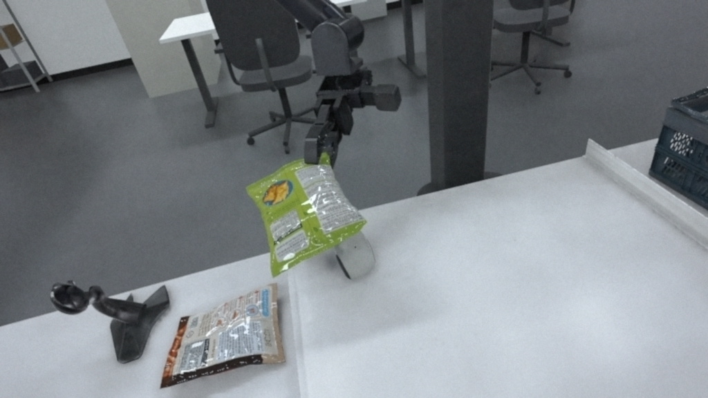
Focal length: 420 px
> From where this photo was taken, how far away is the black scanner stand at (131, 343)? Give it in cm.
78.5 cm
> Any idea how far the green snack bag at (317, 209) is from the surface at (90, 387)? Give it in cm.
51.1 cm
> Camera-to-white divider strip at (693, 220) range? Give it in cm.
74.6 cm
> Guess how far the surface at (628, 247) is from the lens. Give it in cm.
75.4 cm
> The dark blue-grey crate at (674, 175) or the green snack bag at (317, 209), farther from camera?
the dark blue-grey crate
